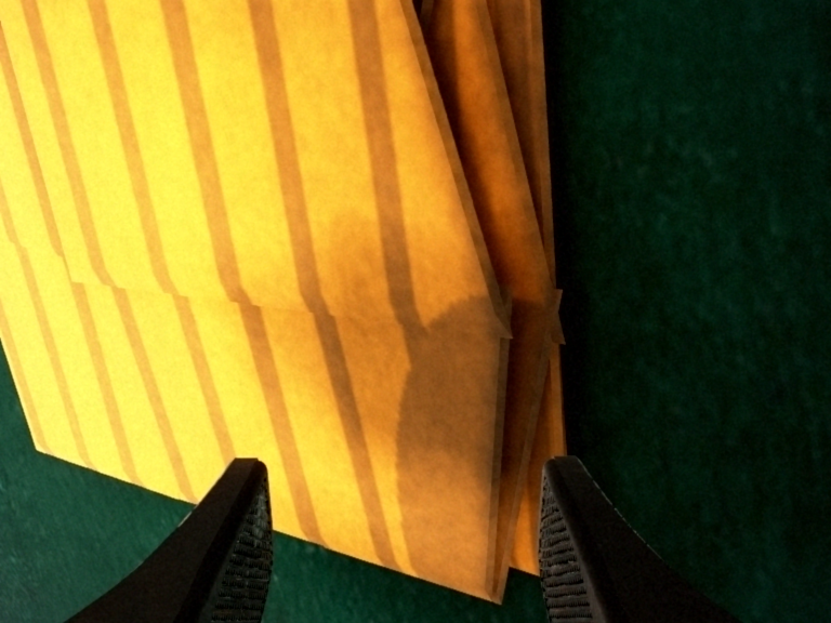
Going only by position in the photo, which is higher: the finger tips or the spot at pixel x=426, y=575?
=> The finger tips are higher in the photo.
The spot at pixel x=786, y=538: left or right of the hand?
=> Right!
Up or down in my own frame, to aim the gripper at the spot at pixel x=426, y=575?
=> You'd move down.
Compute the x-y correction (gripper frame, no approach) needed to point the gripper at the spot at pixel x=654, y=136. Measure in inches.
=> Move the gripper 1.9 in right and 2.3 in up.
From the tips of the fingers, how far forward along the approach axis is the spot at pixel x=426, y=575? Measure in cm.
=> About 5.2 cm, forward only.
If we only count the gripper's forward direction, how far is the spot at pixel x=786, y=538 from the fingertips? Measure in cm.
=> Approximately 2.0 cm.
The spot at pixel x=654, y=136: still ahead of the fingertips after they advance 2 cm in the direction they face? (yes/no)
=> Yes
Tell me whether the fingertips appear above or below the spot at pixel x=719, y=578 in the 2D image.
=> In the 2D image, the fingertips are above the spot at pixel x=719, y=578.
